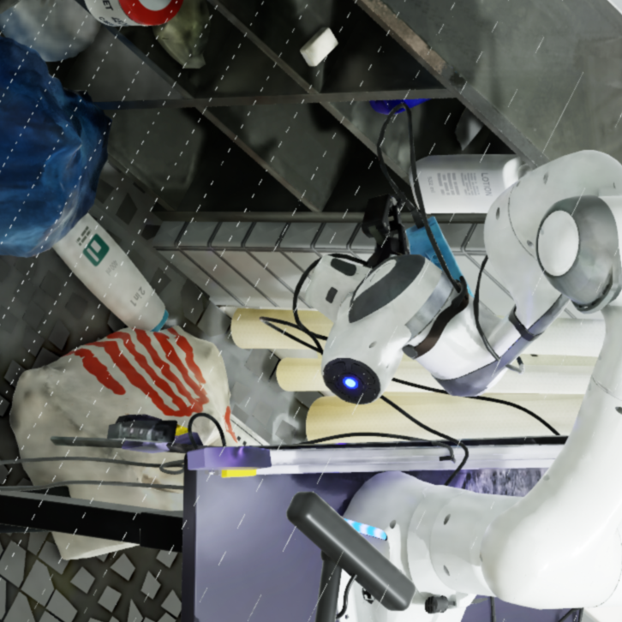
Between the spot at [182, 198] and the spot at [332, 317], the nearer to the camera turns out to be the spot at [332, 317].
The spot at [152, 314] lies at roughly 5.04 meters from the camera.
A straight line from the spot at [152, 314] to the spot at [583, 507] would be 1.36 meters long.
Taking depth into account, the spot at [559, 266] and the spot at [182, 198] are 1.35 meters apart.
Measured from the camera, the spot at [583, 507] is 3.79 meters away.
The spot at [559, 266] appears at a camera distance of 3.77 meters.
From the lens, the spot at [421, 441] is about 4.17 meters away.
